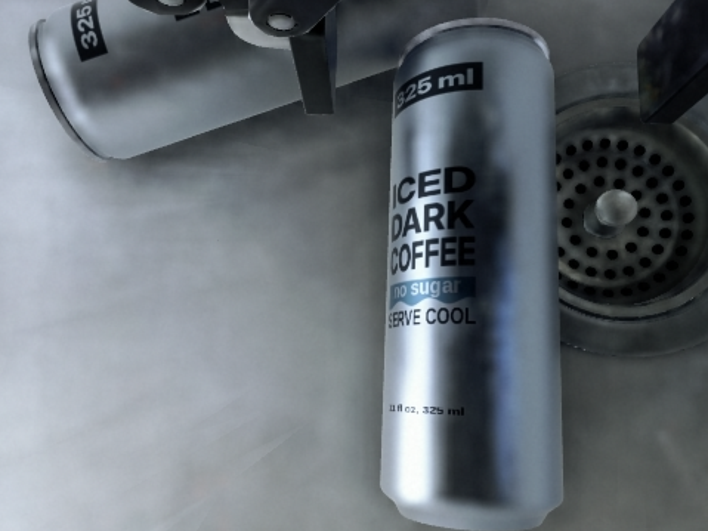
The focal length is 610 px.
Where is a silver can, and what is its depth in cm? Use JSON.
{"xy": [466, 166], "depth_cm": 18.3}
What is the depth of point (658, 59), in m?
0.141
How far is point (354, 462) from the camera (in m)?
0.225
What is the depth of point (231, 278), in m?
0.242
